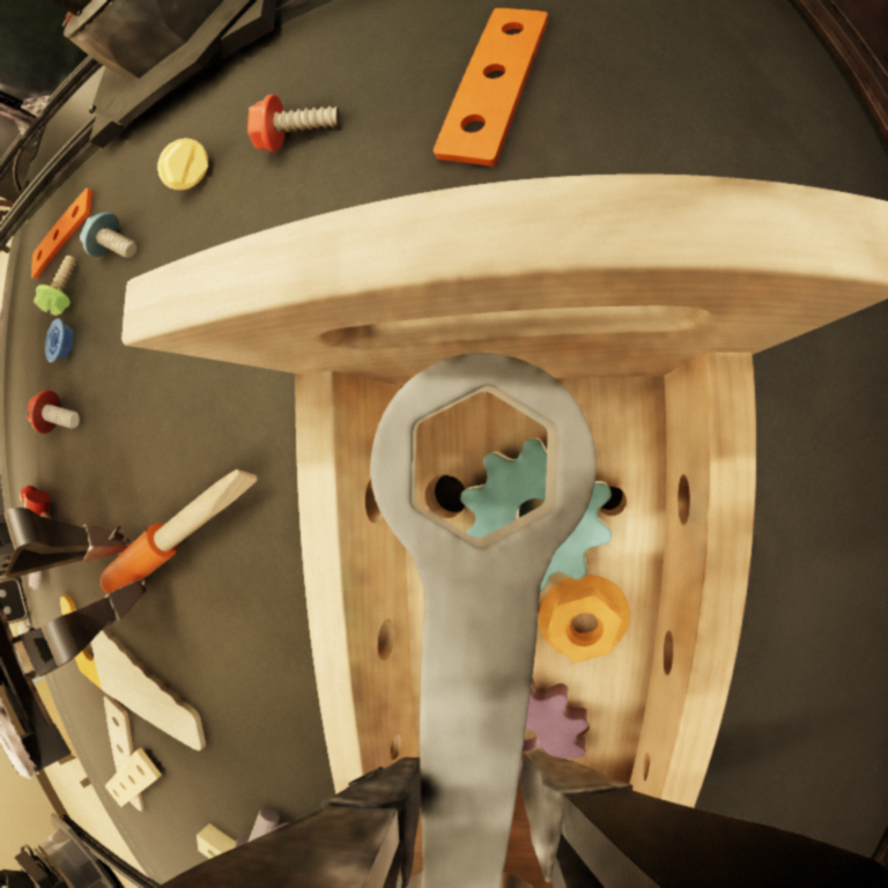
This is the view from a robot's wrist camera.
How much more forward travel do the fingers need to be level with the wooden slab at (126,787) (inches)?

Still 7.1 in.

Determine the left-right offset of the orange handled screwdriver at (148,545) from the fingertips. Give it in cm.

15.8 cm left or so.

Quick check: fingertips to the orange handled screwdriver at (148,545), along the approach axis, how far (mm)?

About 114 mm, forward only.

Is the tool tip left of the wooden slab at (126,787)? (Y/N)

N

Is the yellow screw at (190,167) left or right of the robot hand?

It's left for the yellow screw at (190,167).

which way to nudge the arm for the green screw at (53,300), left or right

Hmm, left.

